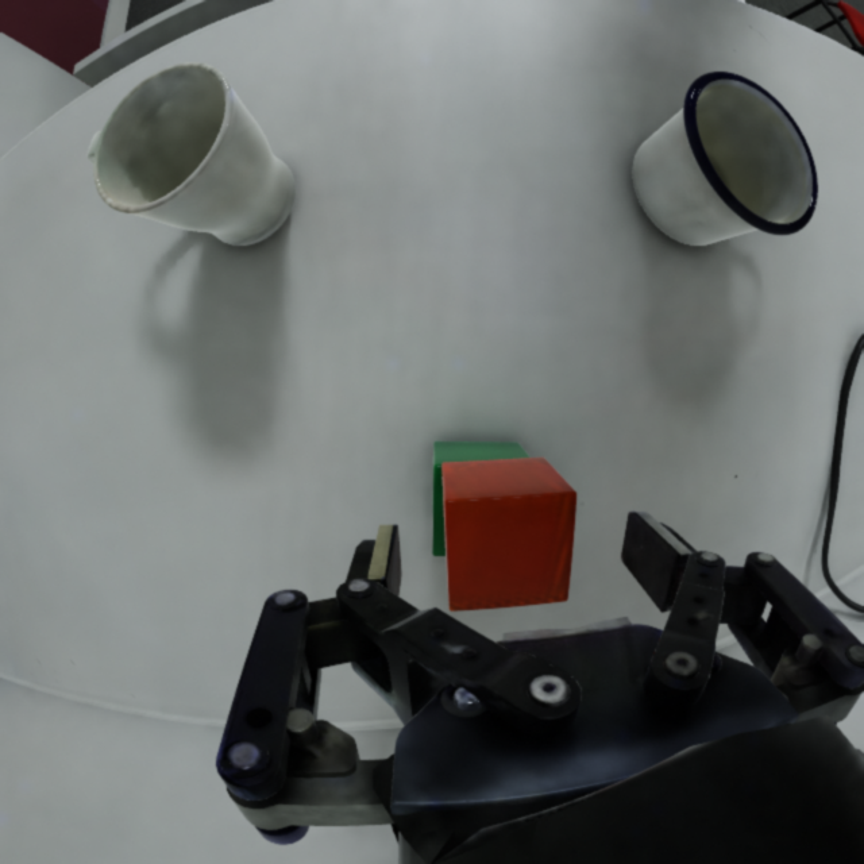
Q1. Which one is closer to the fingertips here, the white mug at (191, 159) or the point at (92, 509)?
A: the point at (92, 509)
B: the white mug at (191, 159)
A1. B

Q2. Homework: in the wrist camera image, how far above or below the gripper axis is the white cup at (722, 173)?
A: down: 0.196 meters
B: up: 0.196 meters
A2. B

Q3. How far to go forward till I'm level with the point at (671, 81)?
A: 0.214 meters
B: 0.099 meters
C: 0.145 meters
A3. B

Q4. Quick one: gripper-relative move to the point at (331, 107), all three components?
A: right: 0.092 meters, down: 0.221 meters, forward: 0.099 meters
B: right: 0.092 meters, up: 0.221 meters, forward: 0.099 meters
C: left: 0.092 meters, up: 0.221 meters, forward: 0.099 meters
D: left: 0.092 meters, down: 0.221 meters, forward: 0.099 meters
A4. C

